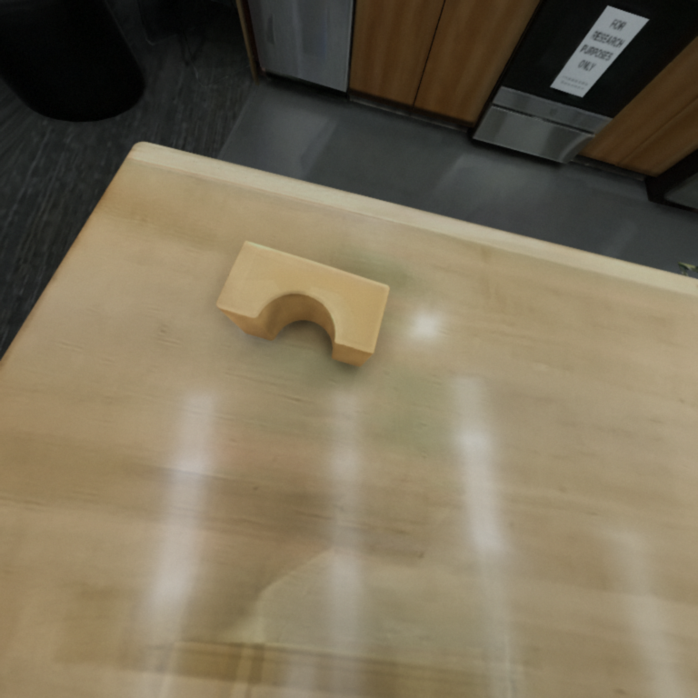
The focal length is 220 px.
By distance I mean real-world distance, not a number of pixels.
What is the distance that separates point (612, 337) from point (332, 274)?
0.21m

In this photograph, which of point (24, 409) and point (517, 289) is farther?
point (517, 289)

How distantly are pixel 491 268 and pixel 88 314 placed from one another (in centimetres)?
26.5

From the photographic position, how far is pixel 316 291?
0.352 ft

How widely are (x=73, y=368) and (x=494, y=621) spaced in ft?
0.85

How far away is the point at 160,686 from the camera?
0.310 ft

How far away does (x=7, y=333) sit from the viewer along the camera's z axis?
0.99 metres

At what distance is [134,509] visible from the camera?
109 millimetres

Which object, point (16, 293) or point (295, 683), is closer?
point (295, 683)

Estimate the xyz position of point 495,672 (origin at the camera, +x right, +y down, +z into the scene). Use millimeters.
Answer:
(71, 157, 108)

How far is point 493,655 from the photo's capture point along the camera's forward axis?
0.360ft

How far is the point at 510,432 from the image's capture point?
0.455 feet

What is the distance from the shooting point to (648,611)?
122mm

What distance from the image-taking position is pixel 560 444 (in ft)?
0.46

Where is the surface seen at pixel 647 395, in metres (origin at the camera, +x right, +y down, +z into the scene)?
(0.209, 0.033, 0.156)

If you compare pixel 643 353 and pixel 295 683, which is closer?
pixel 295 683

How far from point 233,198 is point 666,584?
0.36m

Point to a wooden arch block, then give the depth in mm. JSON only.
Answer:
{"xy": [304, 290], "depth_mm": 107}
